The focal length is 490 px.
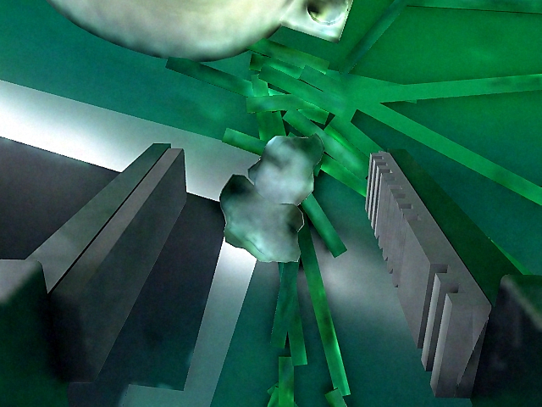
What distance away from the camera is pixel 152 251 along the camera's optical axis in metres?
0.077

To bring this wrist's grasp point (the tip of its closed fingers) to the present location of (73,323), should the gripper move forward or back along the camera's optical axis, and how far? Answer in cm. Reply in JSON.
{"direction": "back", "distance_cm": 5.1}

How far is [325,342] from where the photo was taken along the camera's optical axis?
11.7 cm

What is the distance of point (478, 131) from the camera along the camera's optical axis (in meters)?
0.115

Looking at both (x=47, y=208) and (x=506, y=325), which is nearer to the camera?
(x=506, y=325)

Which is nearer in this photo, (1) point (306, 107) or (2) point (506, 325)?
(2) point (506, 325)

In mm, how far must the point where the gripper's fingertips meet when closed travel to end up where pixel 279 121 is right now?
20

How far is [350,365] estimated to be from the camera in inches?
4.68

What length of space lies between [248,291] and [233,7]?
64 mm

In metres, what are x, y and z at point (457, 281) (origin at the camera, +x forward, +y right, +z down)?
(0.052, 0.020, 0.008)

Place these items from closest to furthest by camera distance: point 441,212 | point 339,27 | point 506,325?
point 506,325 < point 441,212 < point 339,27

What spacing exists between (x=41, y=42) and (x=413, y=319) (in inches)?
4.16

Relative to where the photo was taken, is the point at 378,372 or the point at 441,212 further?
the point at 378,372

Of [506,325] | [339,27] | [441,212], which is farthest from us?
[339,27]

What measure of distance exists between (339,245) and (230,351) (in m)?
0.037

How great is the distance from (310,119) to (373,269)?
0.039 m

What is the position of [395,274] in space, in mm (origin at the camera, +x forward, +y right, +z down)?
(73, 19, 11)

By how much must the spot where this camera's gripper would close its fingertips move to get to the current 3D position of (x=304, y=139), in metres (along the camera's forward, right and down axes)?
(0.012, 0.006, -0.009)

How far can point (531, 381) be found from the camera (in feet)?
0.132

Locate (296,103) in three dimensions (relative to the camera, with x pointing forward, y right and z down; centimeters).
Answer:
(11.4, 0.6, -2.3)

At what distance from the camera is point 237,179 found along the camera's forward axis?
0.370 ft

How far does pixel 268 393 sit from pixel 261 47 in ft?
0.273

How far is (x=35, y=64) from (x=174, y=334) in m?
0.073

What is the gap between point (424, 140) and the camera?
0.113 metres

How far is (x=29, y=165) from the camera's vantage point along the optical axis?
116mm

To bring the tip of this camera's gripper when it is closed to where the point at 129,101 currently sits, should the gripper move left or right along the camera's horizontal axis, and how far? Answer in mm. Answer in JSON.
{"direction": "left", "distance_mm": 35}

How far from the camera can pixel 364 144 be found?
113mm
